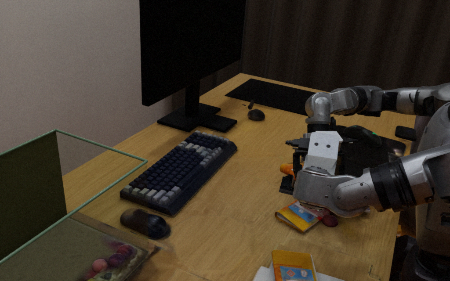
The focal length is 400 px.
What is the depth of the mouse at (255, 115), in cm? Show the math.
True span ~ 6.3 cm
Edges: (247, 115), (264, 115)
Apparent span = 264 - 247 = 17 px
Distance from the camera = focal length * true span / apparent span = 400 * 6.3 / 17 = 148.2 cm
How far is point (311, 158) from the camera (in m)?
0.63
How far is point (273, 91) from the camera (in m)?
1.71
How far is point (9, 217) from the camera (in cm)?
73.0
